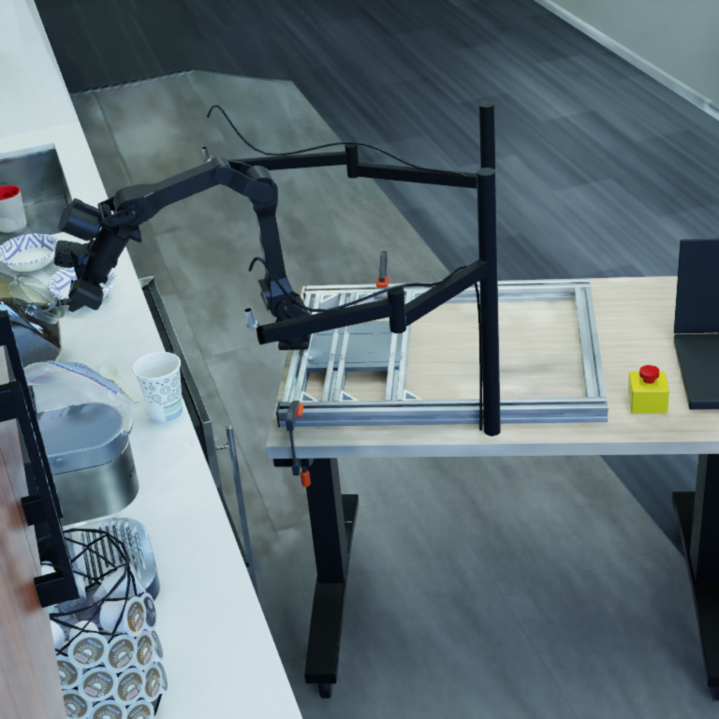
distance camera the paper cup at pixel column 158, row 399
2.30 m.
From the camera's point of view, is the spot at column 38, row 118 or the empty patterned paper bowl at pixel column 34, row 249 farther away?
The spot at column 38, row 118.
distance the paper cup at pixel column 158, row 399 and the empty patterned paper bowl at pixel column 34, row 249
0.83 m.
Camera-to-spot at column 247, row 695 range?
1.78 m.
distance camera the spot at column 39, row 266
2.87 m.
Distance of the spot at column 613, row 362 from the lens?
2.56 m.
